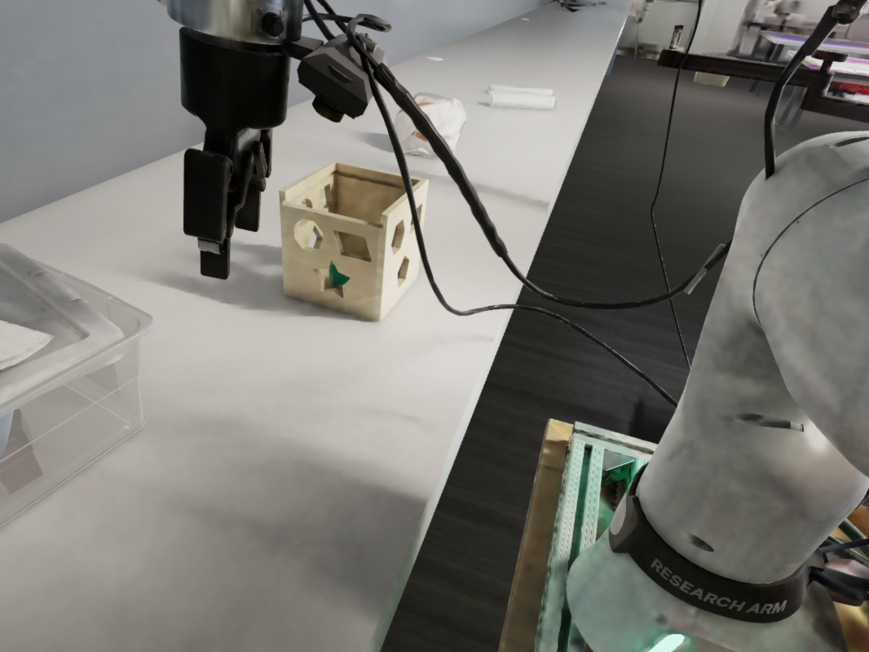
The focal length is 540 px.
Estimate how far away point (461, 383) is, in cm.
60.1
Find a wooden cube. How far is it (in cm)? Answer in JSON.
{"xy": [377, 228], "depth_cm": 60.9}
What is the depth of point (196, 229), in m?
0.382
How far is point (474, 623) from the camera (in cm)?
147.5
